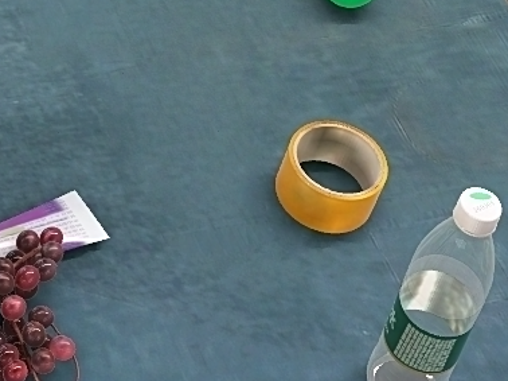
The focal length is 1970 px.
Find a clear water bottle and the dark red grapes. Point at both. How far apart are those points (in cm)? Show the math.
Clear water bottle: at (442, 264), depth ≈ 148.0 cm
Dark red grapes: at (38, 263), depth ≈ 155.9 cm
Offset in the image plane ≈ 31.0 cm
Depth offset = 155.9 − 148.0 = 7.9 cm
Straight-line distance = √(offset in the image plane² + depth offset²) = √(31.0² + 7.9²) = 32.0 cm
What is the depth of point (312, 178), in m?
1.746
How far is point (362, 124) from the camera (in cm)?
180.7
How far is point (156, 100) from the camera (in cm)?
176.8
